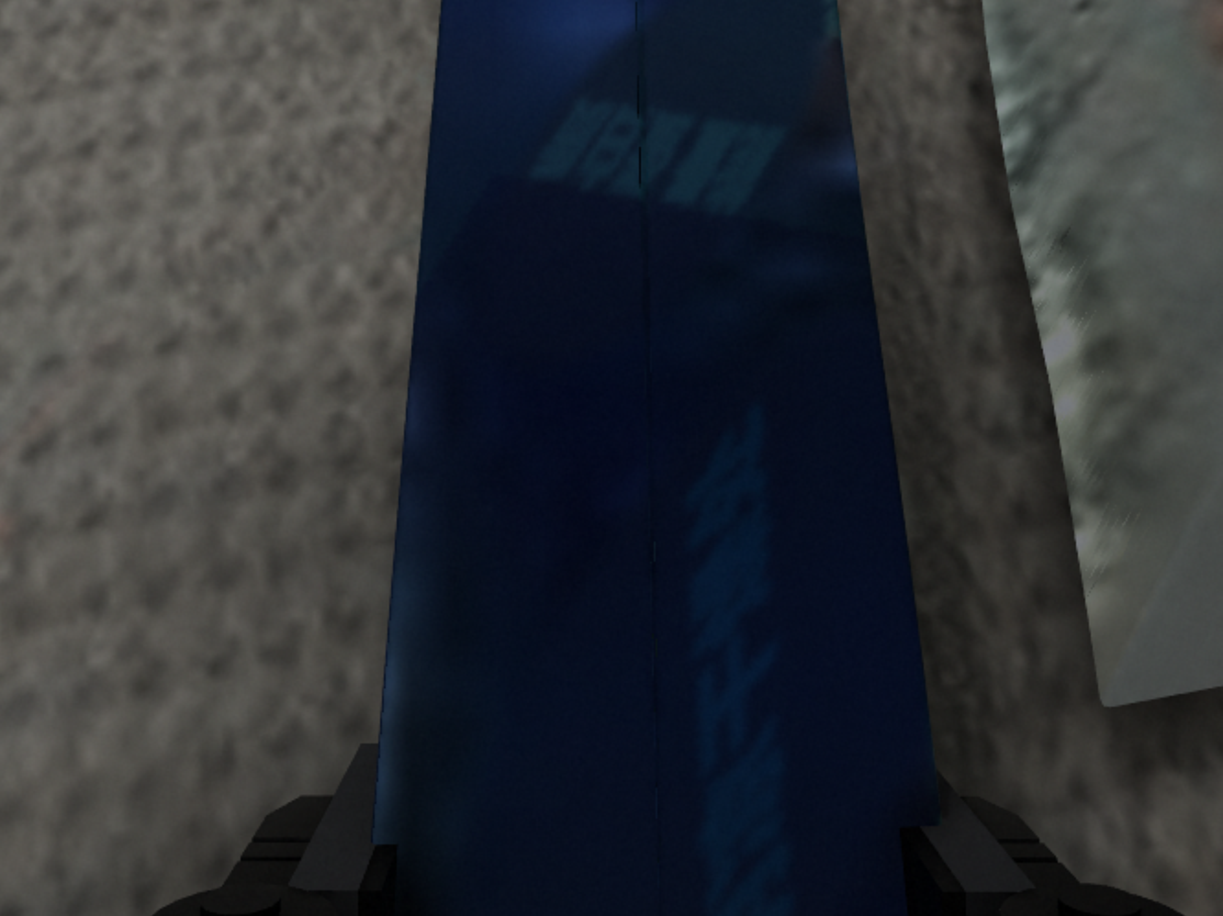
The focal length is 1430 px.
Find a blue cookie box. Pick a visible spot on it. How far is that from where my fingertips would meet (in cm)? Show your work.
Where the fingertips would meet: pixel (639, 874), depth ≈ 12.8 cm
Blue cookie box: pixel (735, 804), depth ≈ 10.9 cm
Ahead = object depth - fingertip depth = 10.9 - 12.8 = -1.9 cm
Right of the fingertips ≈ 0.6 cm
Down from the fingertips ≈ -1.4 cm
Distance = sqrt(ahead^2 + right^2 + down^2) = sqrt((-1.9)^2 + 0.6^2 + (-1.4)^2) = 2.4 cm
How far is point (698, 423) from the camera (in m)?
0.122
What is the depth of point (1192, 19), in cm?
18.2
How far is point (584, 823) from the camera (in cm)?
10.8
